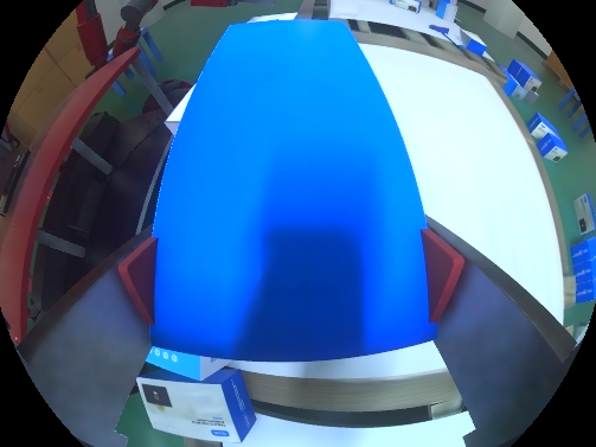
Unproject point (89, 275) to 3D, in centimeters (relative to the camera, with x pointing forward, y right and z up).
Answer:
(2.8, -4.2, -1.1)

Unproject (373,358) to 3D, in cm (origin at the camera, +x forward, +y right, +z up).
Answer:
(25.0, 10.9, -19.4)

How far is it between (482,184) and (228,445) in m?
0.696

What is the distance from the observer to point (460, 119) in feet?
1.257

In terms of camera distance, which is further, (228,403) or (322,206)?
(228,403)

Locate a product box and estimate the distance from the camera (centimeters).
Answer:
(399, 4), 74.4 centimeters

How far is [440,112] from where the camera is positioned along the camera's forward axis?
1.288ft

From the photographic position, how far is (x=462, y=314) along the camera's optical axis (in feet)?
0.105

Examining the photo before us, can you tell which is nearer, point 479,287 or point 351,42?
point 479,287

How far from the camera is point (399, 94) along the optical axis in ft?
1.370

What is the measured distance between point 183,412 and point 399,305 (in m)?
0.329

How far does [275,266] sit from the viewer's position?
0.045m

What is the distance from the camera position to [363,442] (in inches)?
7.82

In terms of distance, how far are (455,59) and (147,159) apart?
1.083 m

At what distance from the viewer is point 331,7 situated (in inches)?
28.77

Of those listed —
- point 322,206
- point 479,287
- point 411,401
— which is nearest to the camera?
point 479,287

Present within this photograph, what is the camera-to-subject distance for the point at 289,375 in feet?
0.827

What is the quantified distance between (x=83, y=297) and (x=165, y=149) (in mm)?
410
